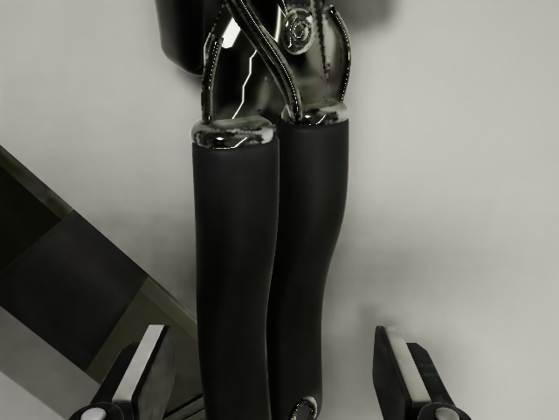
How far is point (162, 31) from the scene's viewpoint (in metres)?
0.115

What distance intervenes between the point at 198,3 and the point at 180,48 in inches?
0.47

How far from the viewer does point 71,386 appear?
20.9 centimetres

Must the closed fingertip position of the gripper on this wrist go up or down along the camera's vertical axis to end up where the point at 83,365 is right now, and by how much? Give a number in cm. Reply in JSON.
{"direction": "down", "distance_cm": 7.0}

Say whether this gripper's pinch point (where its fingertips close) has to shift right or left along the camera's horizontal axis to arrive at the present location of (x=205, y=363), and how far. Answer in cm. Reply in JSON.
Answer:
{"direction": "left", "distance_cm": 2.0}

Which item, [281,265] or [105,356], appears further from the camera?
[105,356]

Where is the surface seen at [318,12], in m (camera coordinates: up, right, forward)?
(0.048, 0.009, 0.112)

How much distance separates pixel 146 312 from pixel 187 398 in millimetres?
150

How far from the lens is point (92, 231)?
0.421 metres

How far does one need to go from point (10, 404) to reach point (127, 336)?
412 mm

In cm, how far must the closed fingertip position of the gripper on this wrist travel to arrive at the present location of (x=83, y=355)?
24.6

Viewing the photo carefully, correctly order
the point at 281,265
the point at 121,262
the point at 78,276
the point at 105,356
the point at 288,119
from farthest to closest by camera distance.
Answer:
the point at 105,356, the point at 121,262, the point at 78,276, the point at 281,265, the point at 288,119

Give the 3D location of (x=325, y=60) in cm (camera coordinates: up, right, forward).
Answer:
(3.9, 1.2, 12.0)

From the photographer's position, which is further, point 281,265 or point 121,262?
point 121,262

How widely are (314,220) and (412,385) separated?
0.050 meters

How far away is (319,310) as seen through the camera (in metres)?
0.165

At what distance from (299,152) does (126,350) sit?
0.256 ft

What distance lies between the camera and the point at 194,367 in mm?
604

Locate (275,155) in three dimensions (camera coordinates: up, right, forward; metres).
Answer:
(0.013, -0.001, 0.114)

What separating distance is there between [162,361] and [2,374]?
0.101 meters

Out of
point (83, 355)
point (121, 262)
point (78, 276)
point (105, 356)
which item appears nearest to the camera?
point (83, 355)

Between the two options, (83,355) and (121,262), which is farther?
(121,262)

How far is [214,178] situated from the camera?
0.107 metres

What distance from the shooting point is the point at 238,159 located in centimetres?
10.6

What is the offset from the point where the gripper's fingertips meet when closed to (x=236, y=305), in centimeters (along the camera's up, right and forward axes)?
(1.8, -1.0, -2.6)

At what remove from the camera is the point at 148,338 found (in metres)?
0.137

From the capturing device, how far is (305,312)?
159mm
